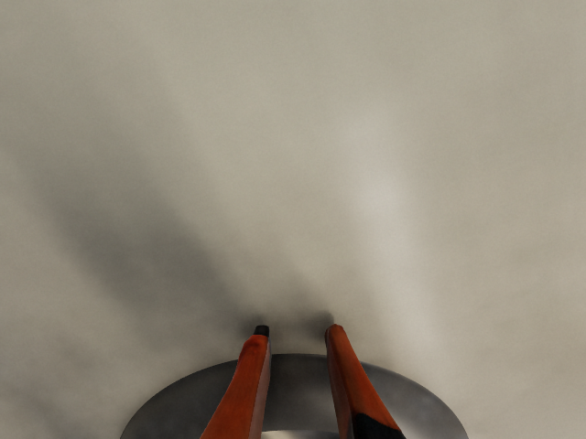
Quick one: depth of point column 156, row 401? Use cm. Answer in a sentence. Point column 156, row 401 sits 11.2 cm from the camera.
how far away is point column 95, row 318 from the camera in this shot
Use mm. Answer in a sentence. From the viewpoint of this photo, point column 95, row 318 is 101 mm away.
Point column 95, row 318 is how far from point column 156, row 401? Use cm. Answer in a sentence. The segment joining point column 156, row 401 and point column 95, row 318 has a length of 6.0 cm.
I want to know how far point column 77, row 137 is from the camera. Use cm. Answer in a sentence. The distance from the camera to point column 77, row 137 is 7.8 cm.
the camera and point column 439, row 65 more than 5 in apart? no
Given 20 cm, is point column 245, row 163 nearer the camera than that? yes
